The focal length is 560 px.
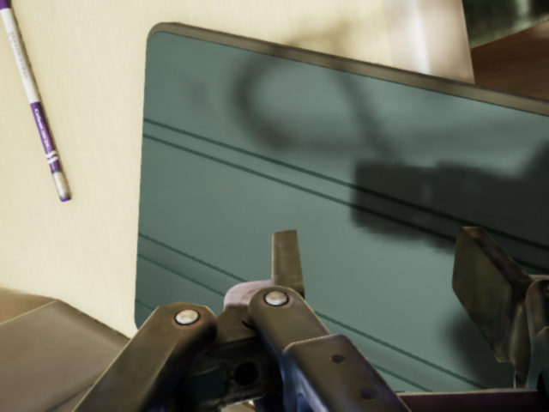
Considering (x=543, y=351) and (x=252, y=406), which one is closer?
(x=543, y=351)

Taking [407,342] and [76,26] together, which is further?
[76,26]

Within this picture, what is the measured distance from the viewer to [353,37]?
0.24m

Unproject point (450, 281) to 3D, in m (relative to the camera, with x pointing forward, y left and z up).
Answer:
(0.236, -0.074, -0.032)

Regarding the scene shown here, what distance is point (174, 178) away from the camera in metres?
0.30

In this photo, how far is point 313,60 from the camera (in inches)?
9.62

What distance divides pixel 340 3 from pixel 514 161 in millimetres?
100

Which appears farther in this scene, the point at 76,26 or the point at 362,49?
the point at 76,26

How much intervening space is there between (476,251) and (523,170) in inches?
2.95

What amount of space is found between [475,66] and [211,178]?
78.3cm

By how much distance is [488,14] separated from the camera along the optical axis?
0.53 m

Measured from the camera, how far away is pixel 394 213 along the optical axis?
0.793 feet

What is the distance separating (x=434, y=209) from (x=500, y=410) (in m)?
0.15

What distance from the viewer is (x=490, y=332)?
0.466ft

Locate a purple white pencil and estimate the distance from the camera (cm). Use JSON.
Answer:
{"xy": [47, 143], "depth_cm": 36.5}

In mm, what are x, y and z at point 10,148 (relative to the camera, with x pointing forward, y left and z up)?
(398, 188, 41)

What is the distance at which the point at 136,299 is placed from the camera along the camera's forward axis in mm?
348

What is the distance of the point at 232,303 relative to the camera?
131mm
